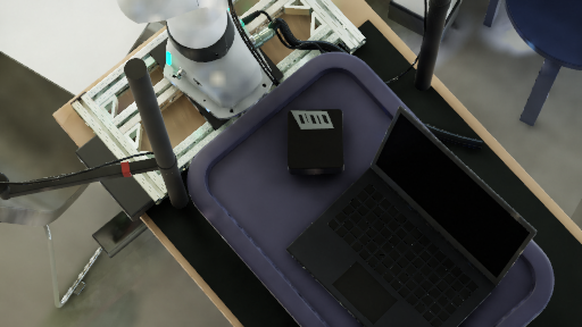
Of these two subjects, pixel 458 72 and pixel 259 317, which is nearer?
pixel 259 317

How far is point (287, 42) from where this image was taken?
9.689 feet

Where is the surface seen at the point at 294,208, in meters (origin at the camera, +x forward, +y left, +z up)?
(2.639, -0.007, -0.079)

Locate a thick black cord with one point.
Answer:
(279, 21)

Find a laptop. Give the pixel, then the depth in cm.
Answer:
(410, 218), 261.1 cm

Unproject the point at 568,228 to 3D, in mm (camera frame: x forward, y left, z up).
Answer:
(2826, -524, -123)

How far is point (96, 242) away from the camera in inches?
145.71

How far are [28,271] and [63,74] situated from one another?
82.4cm

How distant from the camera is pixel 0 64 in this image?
337.0 cm

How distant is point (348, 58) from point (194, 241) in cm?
46.2

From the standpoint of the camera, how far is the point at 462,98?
378.1 cm

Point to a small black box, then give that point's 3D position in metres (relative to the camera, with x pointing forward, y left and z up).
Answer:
(319, 133), at (2.636, -0.051, 0.053)

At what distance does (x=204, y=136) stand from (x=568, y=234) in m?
0.716

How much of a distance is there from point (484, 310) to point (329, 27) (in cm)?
67.2

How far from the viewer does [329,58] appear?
8.865 ft

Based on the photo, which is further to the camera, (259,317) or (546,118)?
(546,118)

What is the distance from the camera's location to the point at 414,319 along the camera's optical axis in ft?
8.398

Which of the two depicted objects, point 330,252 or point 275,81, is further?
point 275,81

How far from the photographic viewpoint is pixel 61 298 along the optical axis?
366.5cm

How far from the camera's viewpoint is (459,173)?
244.5cm
